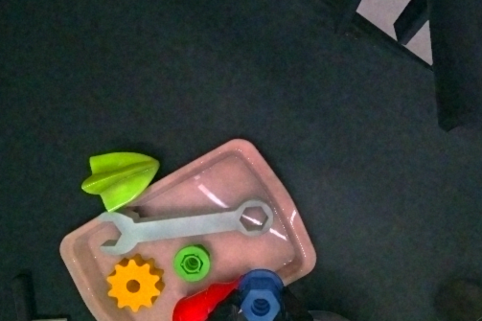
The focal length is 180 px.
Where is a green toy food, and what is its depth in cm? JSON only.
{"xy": [112, 170], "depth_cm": 16.0}
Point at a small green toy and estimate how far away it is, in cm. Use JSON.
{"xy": [189, 270], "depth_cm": 17.5}
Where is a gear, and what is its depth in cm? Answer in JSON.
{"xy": [143, 270], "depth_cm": 17.8}
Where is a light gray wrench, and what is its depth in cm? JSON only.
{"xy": [174, 222], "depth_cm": 17.0}
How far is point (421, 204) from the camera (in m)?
0.187
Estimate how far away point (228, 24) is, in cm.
17.8
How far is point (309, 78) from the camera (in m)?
0.180
